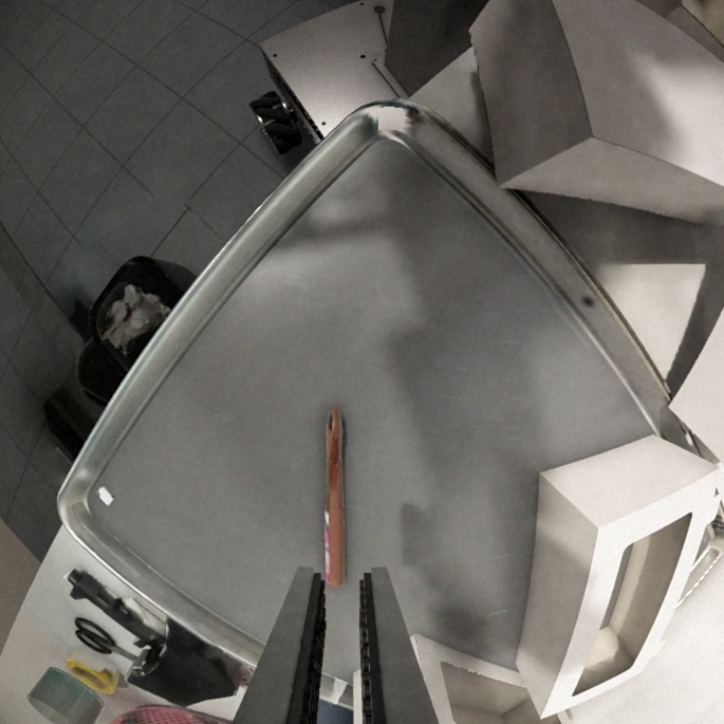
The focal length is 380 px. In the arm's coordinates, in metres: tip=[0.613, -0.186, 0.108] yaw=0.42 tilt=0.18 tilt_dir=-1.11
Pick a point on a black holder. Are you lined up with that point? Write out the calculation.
Black holder: at (196, 662)
Where the gripper would land: (345, 426)
Gap right in the picture ≈ -0.137 m
Gap up in the picture ≈ -0.235 m
Picture right, in the arm's axes = (cos(yaw), sin(yaw)) = (cos(0.42), sin(0.42)) = (0.913, 0.408)
Picture up, in the arm's axes = (-sin(yaw), cos(yaw)) = (-0.408, 0.913)
Move = gap right · picture right + gap up · picture up = -0.137 · (0.913, 0.408) + (-0.235) · (-0.408, 0.913) = (-0.029, -0.270) m
New position = tip + move = (0.613, -0.186) + (-0.029, -0.270) = (0.584, -0.456) m
Distance to move = √((-0.029)² + (-0.270)²) = 0.272 m
Lined up (within 0.02 m)? 0.272 ≥ 0.02, so no
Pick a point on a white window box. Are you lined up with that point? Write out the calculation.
White window box: at (616, 503)
Where the gripper would land: (345, 426)
Gap right in the picture ≈ 0.169 m
Gap up in the picture ≈ -0.039 m
Picture right, in the arm's axes = (cos(yaw), sin(yaw)) = (cos(0.42), sin(0.42)) = (0.913, 0.408)
Picture up, in the arm's axes = (-sin(yaw), cos(yaw)) = (-0.408, 0.913)
Move = gap right · picture right + gap up · picture up = 0.169 · (0.913, 0.408) + (-0.039) · (-0.408, 0.913) = (0.170, 0.033) m
New position = tip + move = (0.613, -0.186) + (0.170, 0.033) = (0.783, -0.153) m
Distance to move = √(0.170² + 0.033²) = 0.173 m
Lined up (within 0.02 m)? 0.173 ≥ 0.02, so no
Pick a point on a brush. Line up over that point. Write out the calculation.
Brush: at (332, 570)
Where the gripper would land: (345, 426)
Gap right in the picture ≈ -0.010 m
Gap up in the picture ≈ -0.111 m
Picture right, in the arm's axes = (cos(yaw), sin(yaw)) = (cos(0.42), sin(0.42)) = (0.913, 0.408)
Picture up, in the arm's axes = (-sin(yaw), cos(yaw)) = (-0.408, 0.913)
Move = gap right · picture right + gap up · picture up = -0.010 · (0.913, 0.408) + (-0.111) · (-0.408, 0.913) = (0.036, -0.105) m
New position = tip + move = (0.613, -0.186) + (0.036, -0.105) = (0.649, -0.291) m
Distance to move = √(0.036² + (-0.105)²) = 0.111 m
Lined up before moving (within 0.02 m)? 0.111 ≥ 0.02, so no
